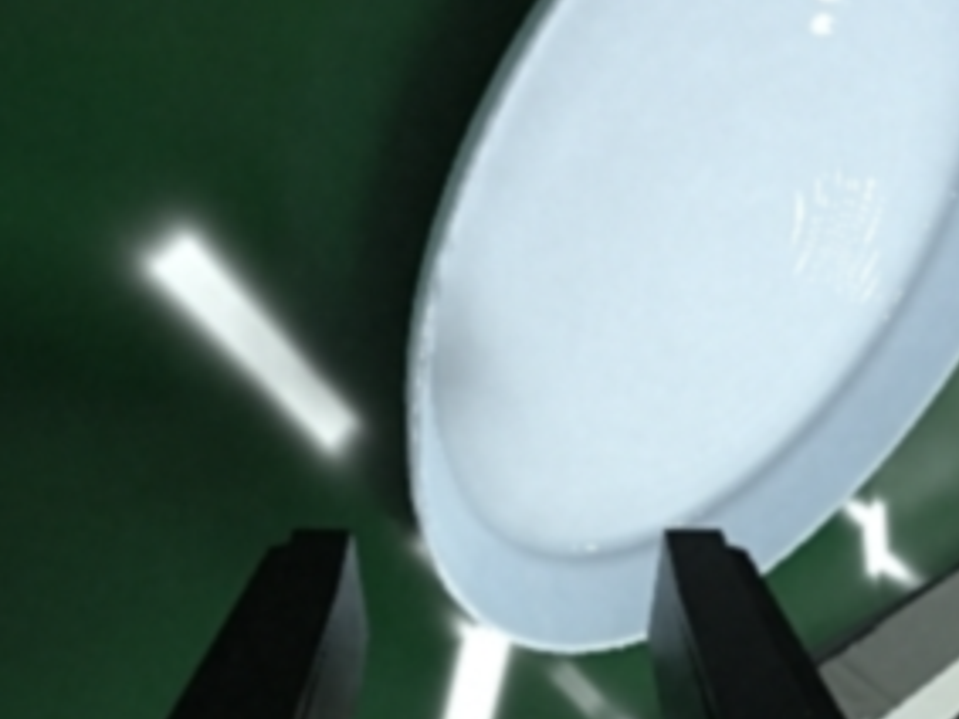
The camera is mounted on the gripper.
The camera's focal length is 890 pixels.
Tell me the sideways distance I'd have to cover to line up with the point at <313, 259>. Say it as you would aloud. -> left three centimetres
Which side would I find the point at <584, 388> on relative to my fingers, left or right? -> right
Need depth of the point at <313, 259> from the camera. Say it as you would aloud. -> thirteen centimetres
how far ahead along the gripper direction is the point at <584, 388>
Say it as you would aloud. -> five centimetres
